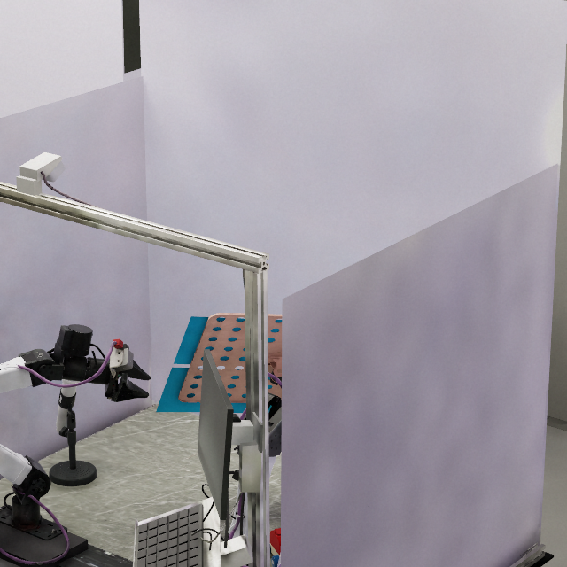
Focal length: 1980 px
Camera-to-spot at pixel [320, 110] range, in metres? 4.64 m
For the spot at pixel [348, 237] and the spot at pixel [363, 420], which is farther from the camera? the spot at pixel [348, 237]
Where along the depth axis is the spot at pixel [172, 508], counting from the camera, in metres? 4.62 m
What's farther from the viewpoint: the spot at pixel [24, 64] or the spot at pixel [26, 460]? the spot at pixel [24, 64]
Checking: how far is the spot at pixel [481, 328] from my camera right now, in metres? 4.12 m
